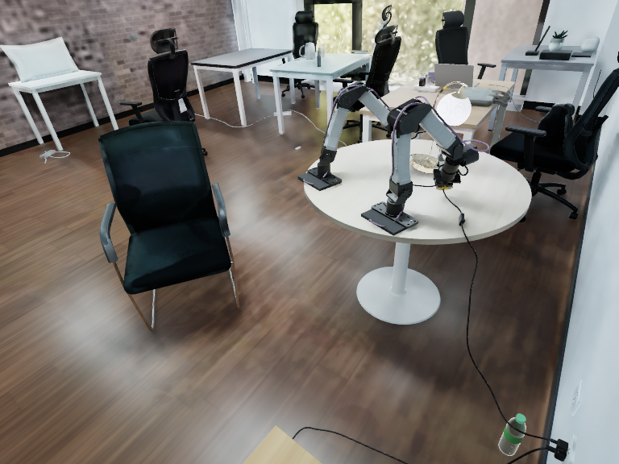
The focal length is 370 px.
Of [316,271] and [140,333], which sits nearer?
[140,333]

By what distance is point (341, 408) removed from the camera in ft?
5.320

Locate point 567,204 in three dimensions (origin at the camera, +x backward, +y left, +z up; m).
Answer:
(-2.670, -1.865, 0.201)

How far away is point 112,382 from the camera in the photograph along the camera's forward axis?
179.8cm

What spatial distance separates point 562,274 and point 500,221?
1.178 metres

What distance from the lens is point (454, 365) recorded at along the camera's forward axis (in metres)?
1.762

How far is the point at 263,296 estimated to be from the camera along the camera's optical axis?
2.229 m

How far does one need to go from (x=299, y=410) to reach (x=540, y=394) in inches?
41.62

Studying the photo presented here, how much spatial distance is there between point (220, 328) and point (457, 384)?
1228mm

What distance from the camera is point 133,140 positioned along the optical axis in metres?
1.919

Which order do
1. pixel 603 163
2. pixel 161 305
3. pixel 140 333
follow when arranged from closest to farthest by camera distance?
pixel 140 333 < pixel 161 305 < pixel 603 163

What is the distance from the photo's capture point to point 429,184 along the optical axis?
1.687 metres

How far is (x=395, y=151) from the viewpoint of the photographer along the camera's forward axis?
1303 millimetres

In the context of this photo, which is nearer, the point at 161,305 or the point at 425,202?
the point at 425,202

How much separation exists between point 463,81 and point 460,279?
165.8 cm

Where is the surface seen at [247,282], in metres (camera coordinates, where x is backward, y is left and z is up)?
(-2.340, 0.395, -0.319)

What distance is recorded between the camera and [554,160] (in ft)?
8.006
